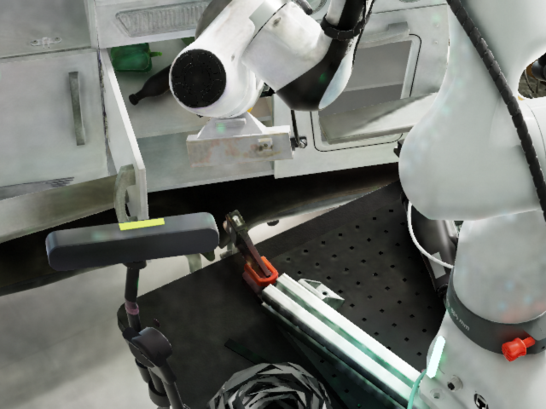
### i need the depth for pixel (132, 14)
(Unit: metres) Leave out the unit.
2.37

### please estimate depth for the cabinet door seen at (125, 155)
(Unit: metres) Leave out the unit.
2.36

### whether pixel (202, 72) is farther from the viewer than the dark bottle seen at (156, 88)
No.

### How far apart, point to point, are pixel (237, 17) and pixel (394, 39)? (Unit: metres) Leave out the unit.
0.44

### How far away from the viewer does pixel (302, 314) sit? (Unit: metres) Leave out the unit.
2.06

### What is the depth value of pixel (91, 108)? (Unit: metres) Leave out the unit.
2.48

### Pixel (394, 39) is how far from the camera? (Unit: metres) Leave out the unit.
2.47

